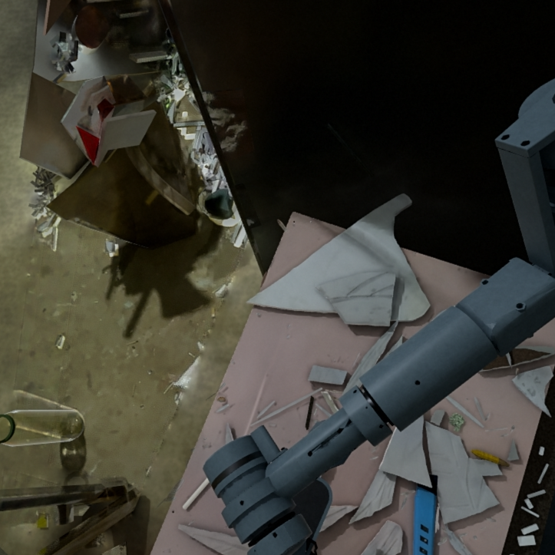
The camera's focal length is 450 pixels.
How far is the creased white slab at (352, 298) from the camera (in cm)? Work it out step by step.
True size ≈ 10.3 cm
Edges: (327, 298), (392, 298)
Size in the image = 392 − 327 = 65 px
Distance = focal length × true size ÷ size in the image = 450 × 10.3 ÷ 65 = 71.3 cm
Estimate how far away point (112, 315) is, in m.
1.582
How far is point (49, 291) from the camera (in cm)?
163.5
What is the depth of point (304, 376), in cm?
72.7
